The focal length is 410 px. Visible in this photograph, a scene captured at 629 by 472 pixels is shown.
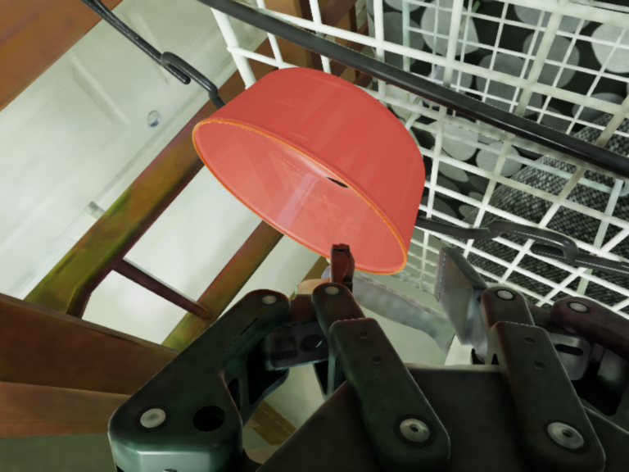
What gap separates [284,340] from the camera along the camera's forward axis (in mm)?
116

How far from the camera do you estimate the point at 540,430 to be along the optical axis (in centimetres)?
7.0

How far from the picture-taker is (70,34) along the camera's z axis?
325mm

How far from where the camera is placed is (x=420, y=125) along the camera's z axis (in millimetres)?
452

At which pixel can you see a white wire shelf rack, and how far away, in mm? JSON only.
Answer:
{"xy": [467, 20], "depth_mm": 337}

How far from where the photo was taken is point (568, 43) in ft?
1.603

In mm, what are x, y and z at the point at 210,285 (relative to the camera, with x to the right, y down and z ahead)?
(-229, 110, 906)

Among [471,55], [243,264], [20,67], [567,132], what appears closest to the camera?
[20,67]

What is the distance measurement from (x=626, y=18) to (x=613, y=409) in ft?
0.329

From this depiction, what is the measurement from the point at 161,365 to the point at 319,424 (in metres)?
0.710

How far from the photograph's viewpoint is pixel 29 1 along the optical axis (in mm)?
293

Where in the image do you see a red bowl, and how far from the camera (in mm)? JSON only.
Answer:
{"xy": [287, 124], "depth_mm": 152}

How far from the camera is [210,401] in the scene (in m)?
0.080

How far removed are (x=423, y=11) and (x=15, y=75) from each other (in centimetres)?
50.6

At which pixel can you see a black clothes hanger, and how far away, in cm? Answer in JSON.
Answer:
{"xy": [527, 128], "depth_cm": 13.7}

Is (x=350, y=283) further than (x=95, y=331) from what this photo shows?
No

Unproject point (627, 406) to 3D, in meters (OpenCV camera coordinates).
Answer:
(0.078, 0.042, 0.102)

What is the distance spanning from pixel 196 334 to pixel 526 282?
64.1 centimetres

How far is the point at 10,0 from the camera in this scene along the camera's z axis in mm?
284

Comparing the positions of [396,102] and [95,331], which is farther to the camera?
[95,331]
